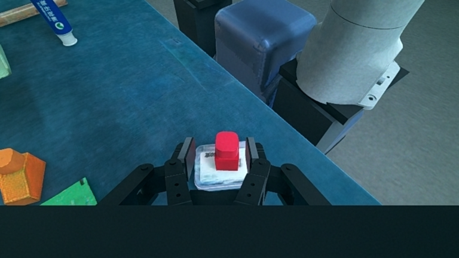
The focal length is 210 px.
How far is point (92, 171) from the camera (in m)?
0.326
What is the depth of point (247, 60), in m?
0.530
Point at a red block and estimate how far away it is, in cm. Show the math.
Location: (228, 156)
Edge pixels: (215, 151), (238, 151)
Apparent size = 238 - 215 = 23 px
Real size ≈ 3.0 cm
Distance = focal length · real size / apparent size = 210 · 3.0 / 23 = 27.4 cm
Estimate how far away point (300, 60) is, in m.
0.418
